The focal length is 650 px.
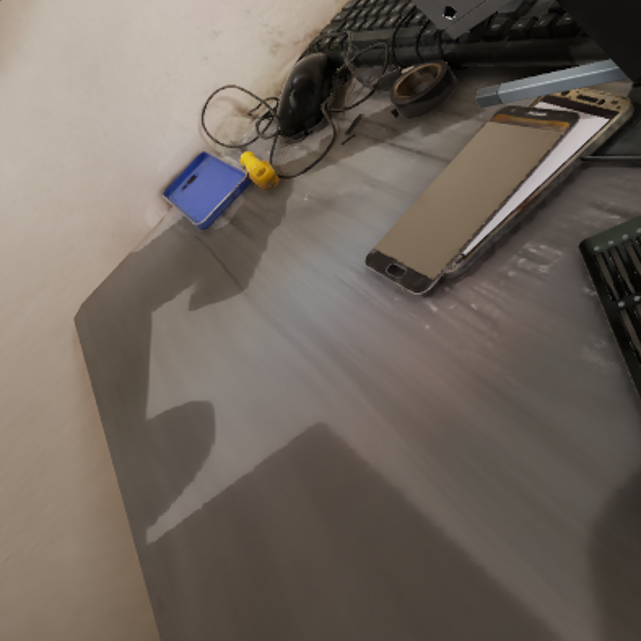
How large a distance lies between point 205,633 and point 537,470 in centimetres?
17.5

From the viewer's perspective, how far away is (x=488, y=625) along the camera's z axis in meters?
0.253

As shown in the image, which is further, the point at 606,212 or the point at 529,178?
the point at 529,178

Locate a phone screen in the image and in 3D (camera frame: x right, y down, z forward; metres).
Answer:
(493, 170), at (0.101, -0.090, 0.381)

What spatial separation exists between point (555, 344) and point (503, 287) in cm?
4.8

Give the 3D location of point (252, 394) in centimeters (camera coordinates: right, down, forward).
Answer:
(-4.3, 4.4, 41.4)

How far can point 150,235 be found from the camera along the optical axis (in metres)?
0.679

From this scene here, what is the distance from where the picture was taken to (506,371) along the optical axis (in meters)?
0.310

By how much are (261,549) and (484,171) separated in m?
0.242

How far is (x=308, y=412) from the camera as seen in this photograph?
1.227 ft

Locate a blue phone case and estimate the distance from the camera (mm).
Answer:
(204,207), 631 mm

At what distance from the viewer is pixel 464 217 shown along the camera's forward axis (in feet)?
1.221

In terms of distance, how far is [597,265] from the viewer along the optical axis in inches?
11.74

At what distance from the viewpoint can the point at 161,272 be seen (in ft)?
1.983

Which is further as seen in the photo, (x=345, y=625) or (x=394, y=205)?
(x=394, y=205)

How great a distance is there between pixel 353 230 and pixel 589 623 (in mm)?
280

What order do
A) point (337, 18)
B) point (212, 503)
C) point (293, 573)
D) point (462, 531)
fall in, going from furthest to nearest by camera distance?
point (337, 18), point (212, 503), point (293, 573), point (462, 531)

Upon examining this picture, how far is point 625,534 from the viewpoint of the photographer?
9.55 inches

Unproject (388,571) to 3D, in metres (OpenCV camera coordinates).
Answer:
(0.027, 0.103, 0.289)
